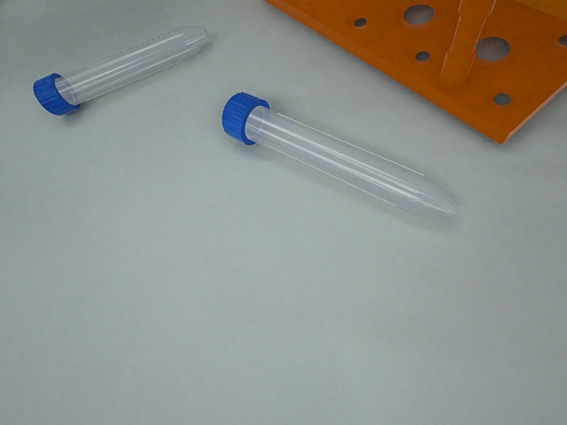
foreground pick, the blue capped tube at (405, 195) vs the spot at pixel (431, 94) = blue capped tube at (405, 195)
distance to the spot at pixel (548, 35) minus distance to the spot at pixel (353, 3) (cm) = -3
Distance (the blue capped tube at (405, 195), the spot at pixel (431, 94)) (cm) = 5
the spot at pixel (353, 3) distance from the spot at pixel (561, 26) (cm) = 9
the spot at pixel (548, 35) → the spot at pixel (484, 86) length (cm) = 3
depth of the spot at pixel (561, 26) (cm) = 13
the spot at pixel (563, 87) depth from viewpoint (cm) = 13
